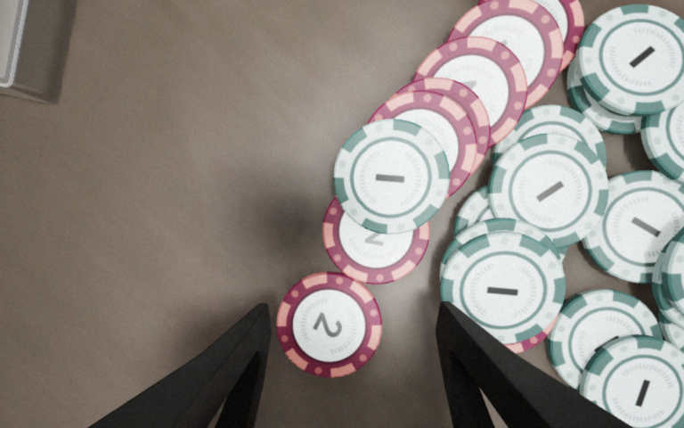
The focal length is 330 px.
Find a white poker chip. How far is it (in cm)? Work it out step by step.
Position in the image: (608, 316)
Edge pixels: (550, 359), (642, 302)
Span in the image = √((642 − 550)² + (359 − 302)²) = 108 px
Actual span ≈ 3.9 cm
Depth = focal length × actual span ÷ span in the image = 330 × 3.9 ÷ 108 = 11.9 cm
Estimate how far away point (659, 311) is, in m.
0.12
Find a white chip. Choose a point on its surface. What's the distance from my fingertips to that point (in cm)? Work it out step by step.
Where the fingertips would meet: pixel (352, 316), depth ≈ 11.1 cm
White chip: pixel (396, 160), depth ≈ 11.1 cm
Ahead = object depth − fingertip depth = 11.1 − 11.1 = 0.0 cm
Right of the fingertips ≈ 1.5 cm
Down from the fingertips ≈ -5.3 cm
Total distance = √(ahead² + right² + down²) = √(0.0² + 1.5² + (-5.3)²) = 5.5 cm
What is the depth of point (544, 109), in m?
0.12
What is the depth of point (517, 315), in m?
0.11
